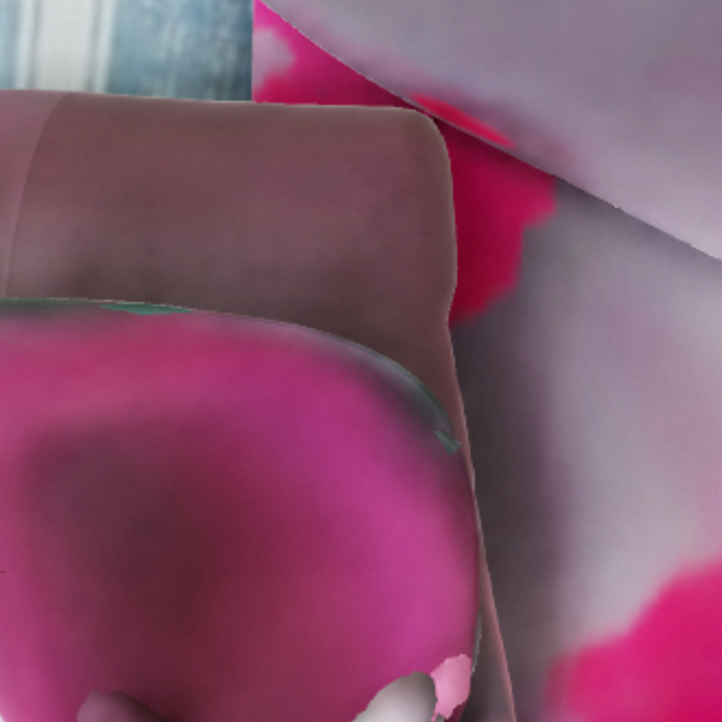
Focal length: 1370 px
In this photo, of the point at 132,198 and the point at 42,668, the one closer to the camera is the point at 42,668.
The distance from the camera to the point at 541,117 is 26.9 centimetres.
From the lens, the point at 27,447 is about 18.2 centimetres away.
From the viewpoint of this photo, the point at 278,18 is 28.4 centimetres away.
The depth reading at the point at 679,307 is 27.9 centimetres.
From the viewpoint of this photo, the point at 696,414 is 28.0 centimetres away.
